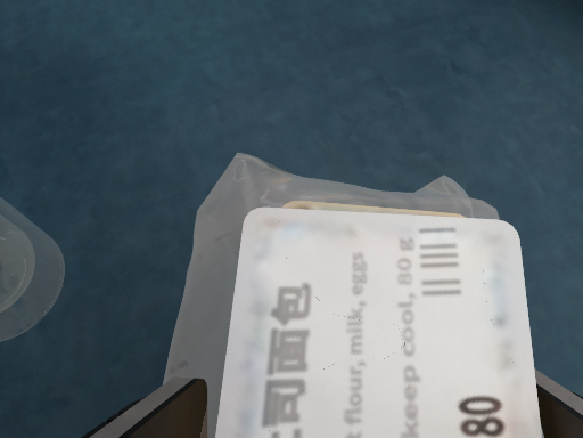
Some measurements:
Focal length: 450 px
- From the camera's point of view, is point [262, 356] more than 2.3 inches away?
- yes
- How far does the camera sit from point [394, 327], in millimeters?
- 105 millimeters
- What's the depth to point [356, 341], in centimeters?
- 10.4 centimeters
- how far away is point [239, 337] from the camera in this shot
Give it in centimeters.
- 10.6 centimeters
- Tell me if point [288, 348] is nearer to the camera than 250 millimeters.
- yes
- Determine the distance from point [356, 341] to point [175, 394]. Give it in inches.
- 1.7 inches
